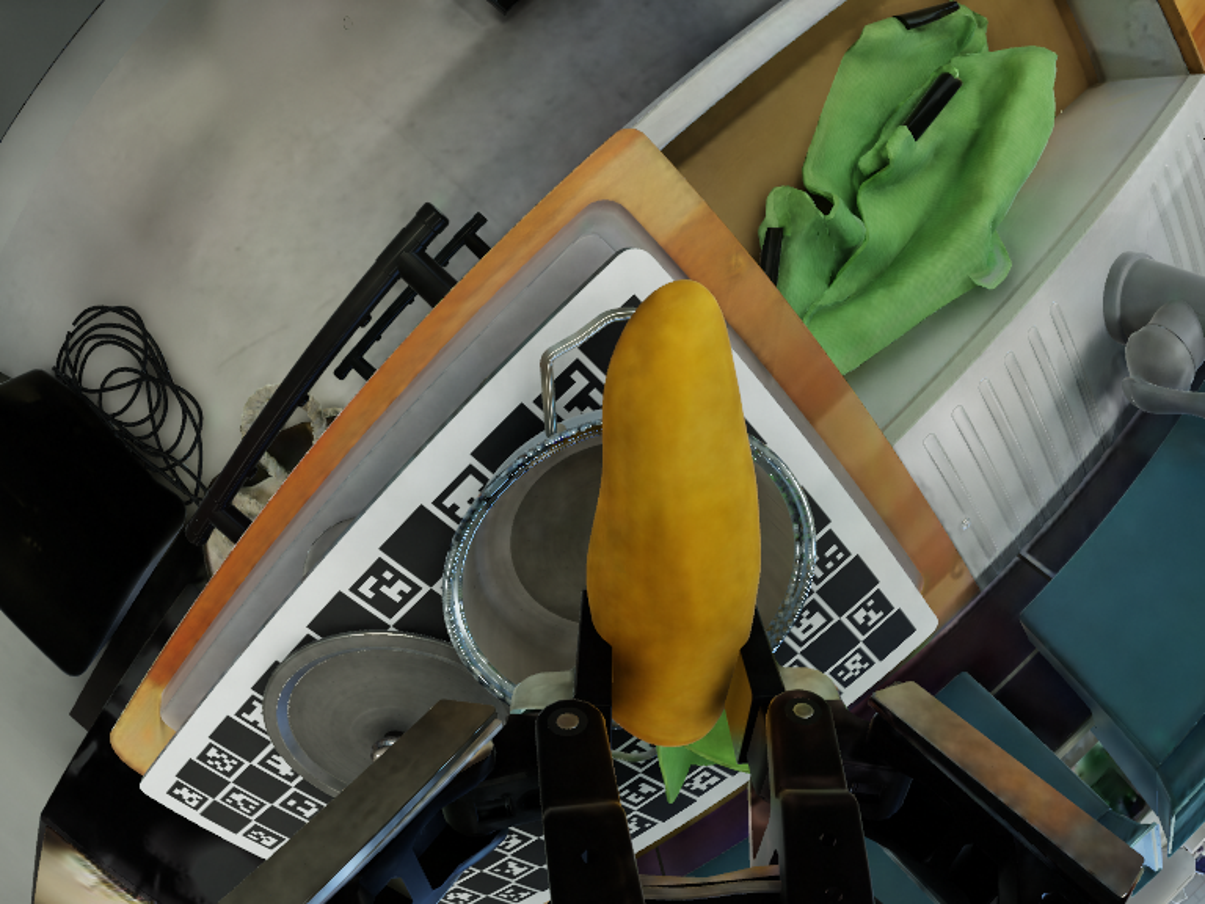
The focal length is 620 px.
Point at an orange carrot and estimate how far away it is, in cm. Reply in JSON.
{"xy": [667, 667], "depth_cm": 11.4}
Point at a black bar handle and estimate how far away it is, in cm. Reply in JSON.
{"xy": [355, 361], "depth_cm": 56.4}
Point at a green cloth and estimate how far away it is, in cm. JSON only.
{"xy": [860, 273], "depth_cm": 28.9}
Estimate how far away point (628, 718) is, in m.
0.127
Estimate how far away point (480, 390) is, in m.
0.156
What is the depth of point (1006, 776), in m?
0.074
